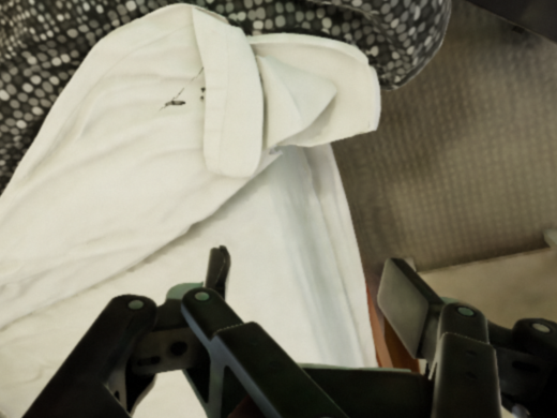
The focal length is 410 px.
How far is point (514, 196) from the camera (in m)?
1.001
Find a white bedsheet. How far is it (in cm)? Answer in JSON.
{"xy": [172, 178], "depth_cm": 40.1}
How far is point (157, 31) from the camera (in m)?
0.355
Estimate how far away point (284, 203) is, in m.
0.466
